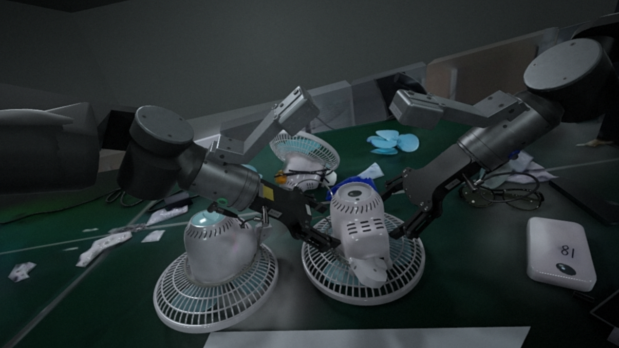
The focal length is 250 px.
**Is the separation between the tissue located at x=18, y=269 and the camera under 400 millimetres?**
Nope

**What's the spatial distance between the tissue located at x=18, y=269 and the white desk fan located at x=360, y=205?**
Approx. 876 millimetres

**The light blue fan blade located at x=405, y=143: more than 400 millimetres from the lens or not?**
Yep

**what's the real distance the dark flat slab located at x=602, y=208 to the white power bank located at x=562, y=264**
Approx. 198 millimetres

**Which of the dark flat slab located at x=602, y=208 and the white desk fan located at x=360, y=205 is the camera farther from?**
The dark flat slab

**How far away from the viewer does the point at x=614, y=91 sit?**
Approx. 259 millimetres

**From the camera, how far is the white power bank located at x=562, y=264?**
Approx. 358 millimetres

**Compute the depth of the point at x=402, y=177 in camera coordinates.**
Approx. 396 millimetres

